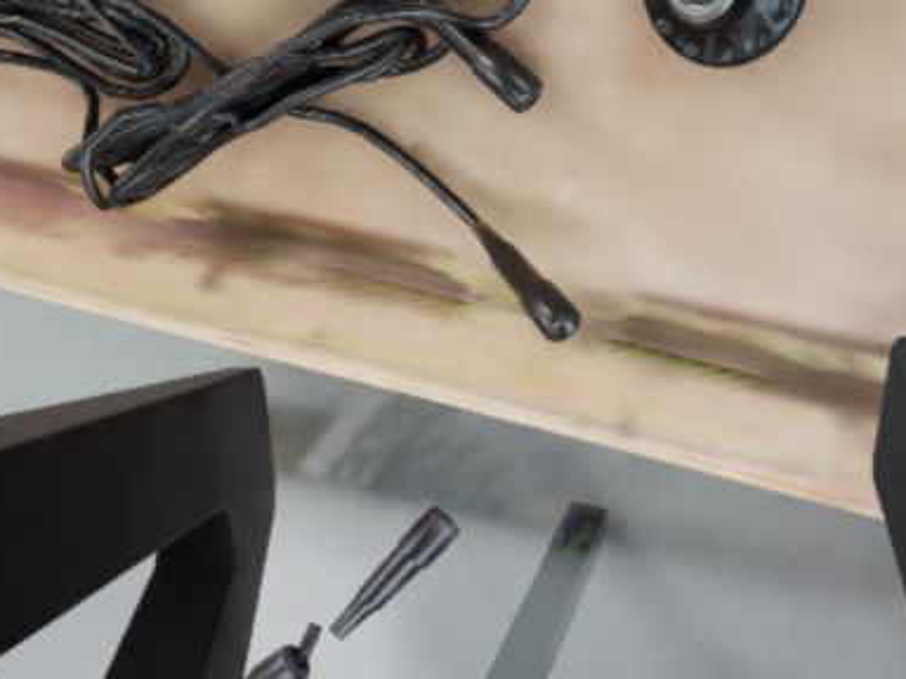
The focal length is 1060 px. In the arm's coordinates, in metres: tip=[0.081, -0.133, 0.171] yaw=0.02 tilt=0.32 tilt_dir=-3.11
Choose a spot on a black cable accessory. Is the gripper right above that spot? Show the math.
Black cable accessory: at (109, 149)
Spot straight below the gripper: (778, 54)
Error right in the picture ~ -0.177 m
Error up in the picture ~ -0.029 m
Picture right, in the arm's axes = (cos(yaw), sin(yaw)) = (cos(0.02), sin(0.02)) = (1.000, 0.020)
Picture up, in the arm's axes = (-sin(yaw), cos(yaw)) = (-0.020, 1.000)
Move = error right * picture right + error up * picture up = -0.177 * (1.000, 0.020) + (-0.029) * (-0.020, 1.000) = (-0.176, -0.033) m
New position = tip + move = (0.081, -0.133) + (-0.176, -0.033) = (-0.095, -0.166) m
Distance to move = sqrt((-0.176)**2 + (-0.033)**2) = 0.179 m
Lined up (within 0.02 m)? 0.179 >= 0.02, so no
